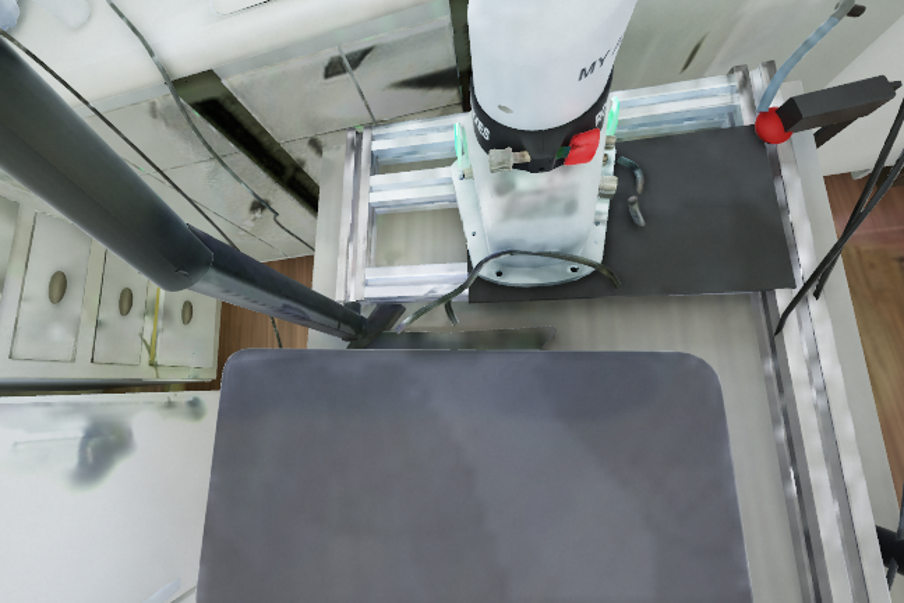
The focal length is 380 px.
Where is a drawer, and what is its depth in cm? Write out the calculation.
Pixel: (53, 271)
Opposite edges: (41, 359), (65, 222)
Span in the image = √((65 − 41)² + (359 − 222)²) = 139 px
Physical span ≈ 34.0 cm
Depth = focal length × physical span ÷ span in the image = 380 × 34.0 ÷ 139 = 92.9 cm
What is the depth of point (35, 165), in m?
0.143
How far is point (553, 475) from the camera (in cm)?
26.8
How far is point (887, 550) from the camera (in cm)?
31.7
